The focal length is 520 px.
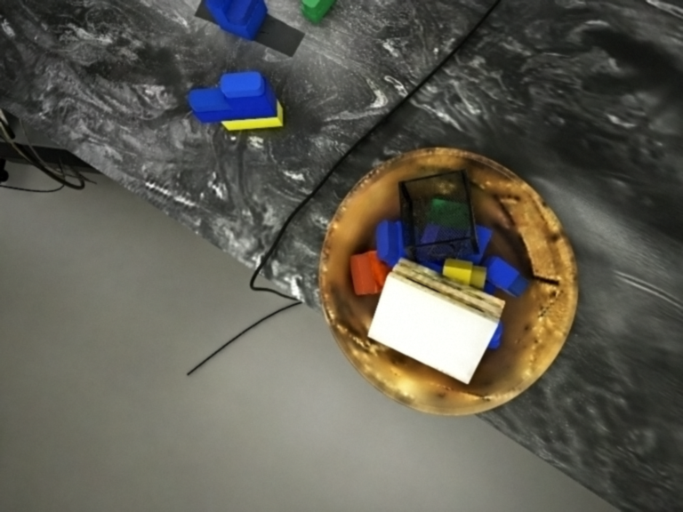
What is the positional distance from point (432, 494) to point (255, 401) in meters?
0.66

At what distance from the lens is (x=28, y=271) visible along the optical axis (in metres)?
1.96

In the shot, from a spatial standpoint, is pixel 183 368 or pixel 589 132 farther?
pixel 183 368

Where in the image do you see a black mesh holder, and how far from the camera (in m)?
[405, 192], 0.785 m

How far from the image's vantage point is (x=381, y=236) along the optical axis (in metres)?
0.78

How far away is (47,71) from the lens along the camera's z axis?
0.94 metres

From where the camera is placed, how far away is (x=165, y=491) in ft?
5.87

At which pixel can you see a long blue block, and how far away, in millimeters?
(201,102), 795 millimeters

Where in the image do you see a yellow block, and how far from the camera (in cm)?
[457, 271], 72.6 cm

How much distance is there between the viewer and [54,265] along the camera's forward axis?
6.387 feet

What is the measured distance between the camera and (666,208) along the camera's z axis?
0.79 m

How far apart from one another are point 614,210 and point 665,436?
0.34m

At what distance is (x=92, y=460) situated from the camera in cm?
183.2

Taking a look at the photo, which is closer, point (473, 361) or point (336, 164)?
point (473, 361)

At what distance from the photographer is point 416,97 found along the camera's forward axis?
857 millimetres

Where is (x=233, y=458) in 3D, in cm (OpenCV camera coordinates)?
(-36.9, 69.1, 177.7)

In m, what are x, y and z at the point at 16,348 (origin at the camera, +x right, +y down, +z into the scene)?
(-1.200, 0.343, 1.920)

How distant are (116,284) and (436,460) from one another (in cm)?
128.4

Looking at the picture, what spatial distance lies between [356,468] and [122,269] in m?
1.09

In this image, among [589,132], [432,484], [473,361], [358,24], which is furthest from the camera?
[432,484]
